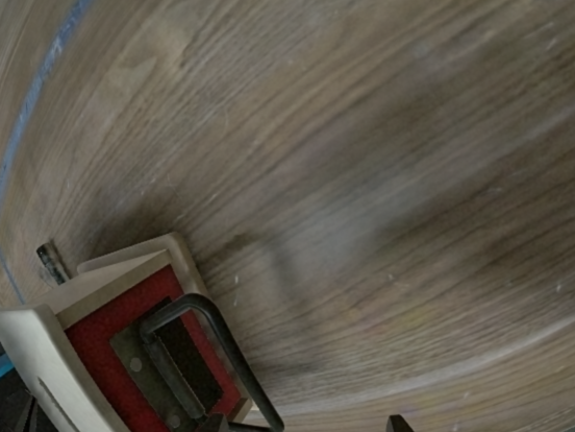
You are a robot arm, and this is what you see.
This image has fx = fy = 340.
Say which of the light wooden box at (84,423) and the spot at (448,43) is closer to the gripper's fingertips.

The light wooden box at (84,423)

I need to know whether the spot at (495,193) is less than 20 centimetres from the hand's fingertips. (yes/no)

Yes

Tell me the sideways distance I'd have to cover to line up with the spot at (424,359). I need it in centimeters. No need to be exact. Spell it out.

Seven centimetres to the right

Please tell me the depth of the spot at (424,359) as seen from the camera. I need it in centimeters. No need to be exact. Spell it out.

Seventeen centimetres

